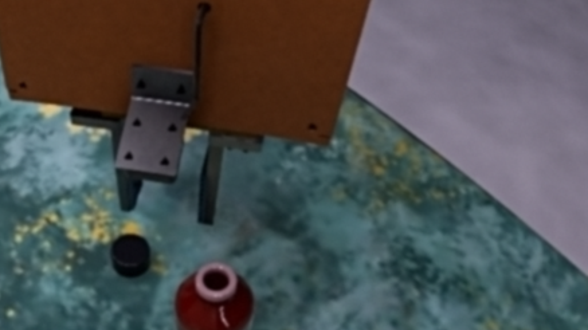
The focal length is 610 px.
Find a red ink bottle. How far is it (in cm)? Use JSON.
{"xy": [208, 326], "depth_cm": 32.8}
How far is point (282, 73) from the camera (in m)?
0.247
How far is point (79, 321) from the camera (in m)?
0.353
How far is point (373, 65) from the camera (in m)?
1.845
